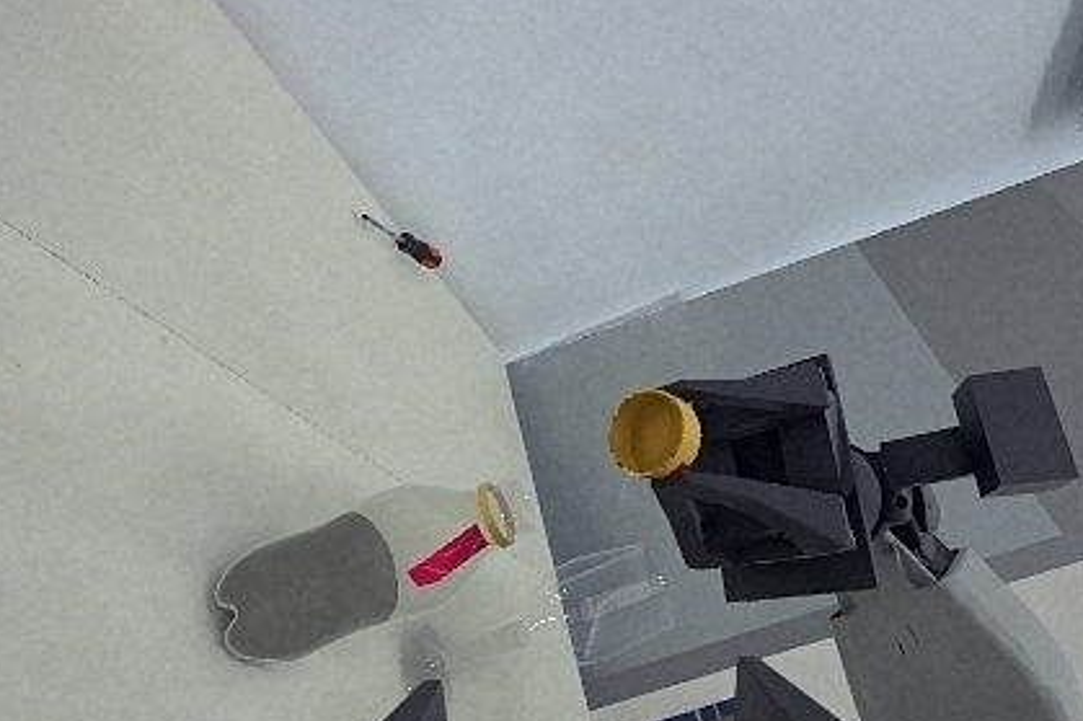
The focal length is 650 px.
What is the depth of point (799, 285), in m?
1.06
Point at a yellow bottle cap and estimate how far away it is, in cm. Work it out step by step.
Pixel: (652, 450)
Edge pixels: (635, 475), (674, 397)
Size in pixels = sqrt((674 - 635)**2 + (475 - 397)**2) = 87 px
Physical size ~ 3.1 cm
Depth = focal length * physical size / size in pixels = 650 * 3.1 / 87 = 23.2 cm
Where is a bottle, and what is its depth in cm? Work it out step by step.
Pixel: (378, 574)
Edge pixels: (235, 614), (532, 505)
Size in pixels = sqrt((532 - 235)**2 + (614 - 505)**2) = 316 px
Physical size ~ 14.1 cm
Depth = focal length * physical size / size in pixels = 650 * 14.1 / 316 = 29.0 cm
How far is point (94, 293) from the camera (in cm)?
31.1
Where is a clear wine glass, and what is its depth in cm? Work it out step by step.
Pixel: (593, 600)
Edge pixels: (401, 673), (664, 585)
Size in pixels = sqrt((664 - 401)**2 + (673 - 585)**2) = 277 px
Physical size ~ 18.7 cm
Depth = focal length * physical size / size in pixels = 650 * 18.7 / 277 = 43.9 cm
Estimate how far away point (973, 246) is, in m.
1.02
